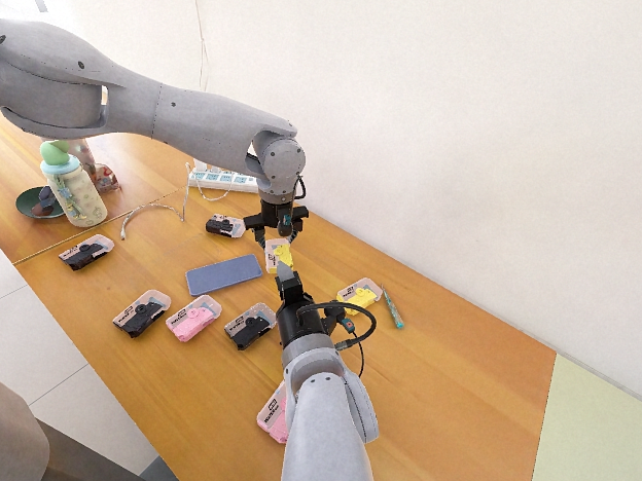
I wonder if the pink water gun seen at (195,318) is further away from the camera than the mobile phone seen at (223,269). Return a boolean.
False

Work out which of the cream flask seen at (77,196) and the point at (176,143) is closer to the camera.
The point at (176,143)

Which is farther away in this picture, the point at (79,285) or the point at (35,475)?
The point at (79,285)

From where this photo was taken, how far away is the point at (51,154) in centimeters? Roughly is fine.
64 cm

